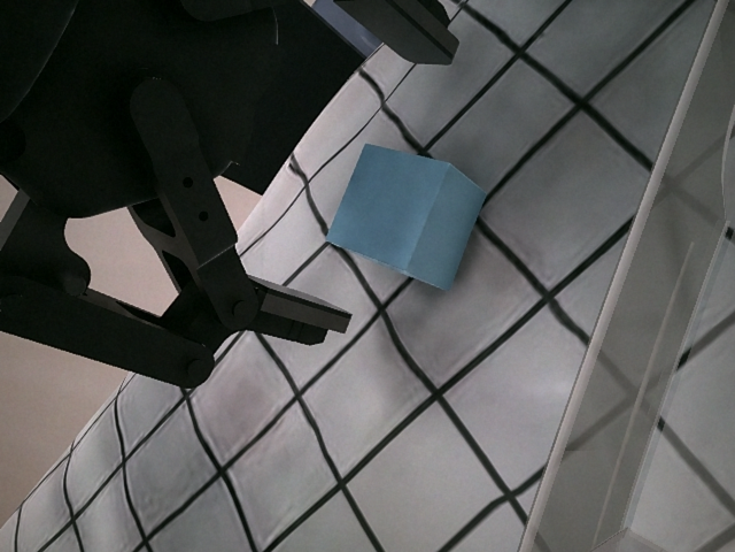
[request] Determine the distance from point 115,43 to the light blue cube at 394,198. I need it in millimeters. Number only.
[reply] 93
[request] How far back from the lens is the light blue cube at 394,198? I need it in millimeters. Number only.
[reply] 199
[request] Based on this photo, what's the distance between point 99,61 and point 254,292? I need it in millimeters. Number only.
[reply] 68
[request] Is the distance from the camera to point 539,230 smaller than the distance from the camera to point 254,292?
[reply] no
[request] Need depth of point 396,491 from the camera. I need it in millimeters. Number only.
[reply] 211
